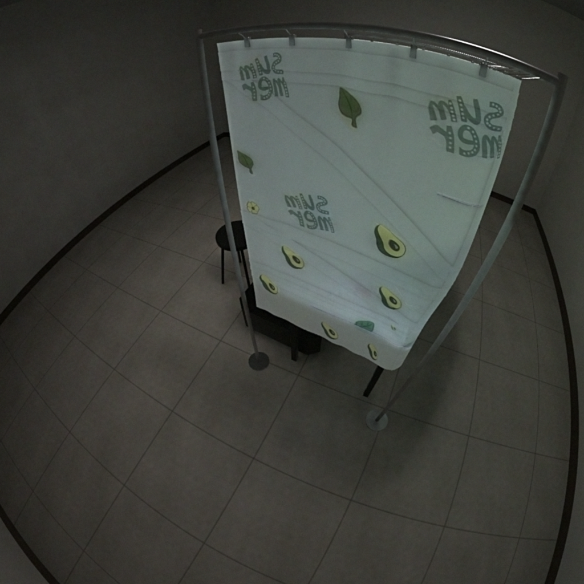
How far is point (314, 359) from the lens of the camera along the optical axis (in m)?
1.905

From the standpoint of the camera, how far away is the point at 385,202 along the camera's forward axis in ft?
2.340

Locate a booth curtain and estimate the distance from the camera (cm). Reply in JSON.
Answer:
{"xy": [437, 300], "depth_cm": 85.7}

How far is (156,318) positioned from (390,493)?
202.7 cm

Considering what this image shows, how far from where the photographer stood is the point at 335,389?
1763 mm

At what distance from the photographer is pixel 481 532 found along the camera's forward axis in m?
1.061

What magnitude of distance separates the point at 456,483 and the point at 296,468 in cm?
97.2

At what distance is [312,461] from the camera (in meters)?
1.472

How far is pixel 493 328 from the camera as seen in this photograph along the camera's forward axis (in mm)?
1994

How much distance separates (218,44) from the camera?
60.1 centimetres

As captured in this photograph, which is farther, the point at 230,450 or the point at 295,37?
the point at 230,450

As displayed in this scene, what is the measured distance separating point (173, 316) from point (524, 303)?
3.084 meters

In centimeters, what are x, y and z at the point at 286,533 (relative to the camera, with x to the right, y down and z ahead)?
(-2.9, 128.2, 119.8)

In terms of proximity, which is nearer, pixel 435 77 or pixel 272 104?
pixel 435 77

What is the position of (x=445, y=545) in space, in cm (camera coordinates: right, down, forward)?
(86.3, 142.4, 105.6)

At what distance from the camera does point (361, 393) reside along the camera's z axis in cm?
173.5

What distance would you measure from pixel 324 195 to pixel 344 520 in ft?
5.166

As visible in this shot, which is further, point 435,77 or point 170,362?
point 170,362
